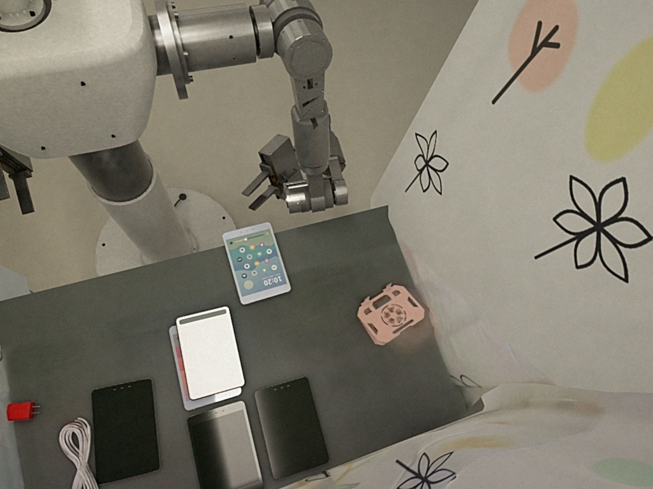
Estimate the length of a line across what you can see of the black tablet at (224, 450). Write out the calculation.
True size ≈ 13.5 cm
Opposite edges: (194, 457), (254, 444)
Apparent size = √((254 - 194)² + (457 - 444)²) = 61 px
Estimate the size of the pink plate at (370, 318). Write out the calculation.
True size ≈ 15.0 cm
Opposite edges: (364, 328), (412, 296)
Apparent size = √((412 - 364)² + (328 - 296)²) = 58 px
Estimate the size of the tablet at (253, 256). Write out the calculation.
True size ≈ 20.2 cm
Opposite edges: (245, 227), (266, 298)
Apparent size = √((266 - 245)² + (298 - 227)²) = 74 px
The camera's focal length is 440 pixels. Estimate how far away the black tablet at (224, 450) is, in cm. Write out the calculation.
Depth = focal length · true size / apparent size = 440 · 13.5 / 61 = 97.4 cm
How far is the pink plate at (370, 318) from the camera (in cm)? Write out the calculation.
Depth = focal length · true size / apparent size = 440 · 15.0 / 58 = 113.8 cm
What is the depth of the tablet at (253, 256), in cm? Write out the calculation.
Depth = focal length · true size / apparent size = 440 · 20.2 / 74 = 120.1 cm
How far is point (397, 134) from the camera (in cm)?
225.7
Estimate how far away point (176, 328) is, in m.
1.08
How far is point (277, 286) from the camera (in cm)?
115.3
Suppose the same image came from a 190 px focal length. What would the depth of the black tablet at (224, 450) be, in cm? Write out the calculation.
Depth = focal length · true size / apparent size = 190 · 13.5 / 61 = 42.0 cm
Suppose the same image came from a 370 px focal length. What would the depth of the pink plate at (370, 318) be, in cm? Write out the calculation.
Depth = focal length · true size / apparent size = 370 · 15.0 / 58 = 95.7 cm
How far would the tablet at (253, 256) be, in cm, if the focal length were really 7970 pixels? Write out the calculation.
Depth = focal length · true size / apparent size = 7970 · 20.2 / 74 = 2175.6 cm
